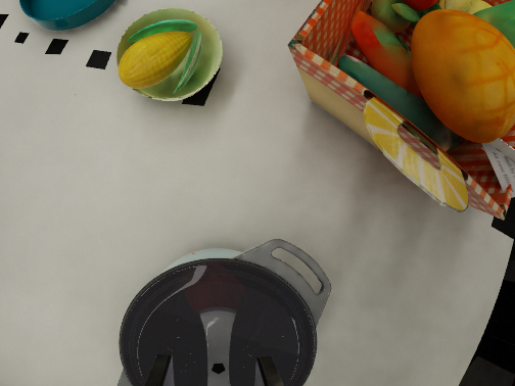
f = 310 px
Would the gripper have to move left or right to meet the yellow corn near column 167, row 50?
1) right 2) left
2
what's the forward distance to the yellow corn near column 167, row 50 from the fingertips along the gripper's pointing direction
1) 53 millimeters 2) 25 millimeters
1
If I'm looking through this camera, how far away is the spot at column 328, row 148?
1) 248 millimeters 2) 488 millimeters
1
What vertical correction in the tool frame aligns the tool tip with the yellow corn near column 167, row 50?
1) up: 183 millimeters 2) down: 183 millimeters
1
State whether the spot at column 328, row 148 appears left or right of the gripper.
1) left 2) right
2
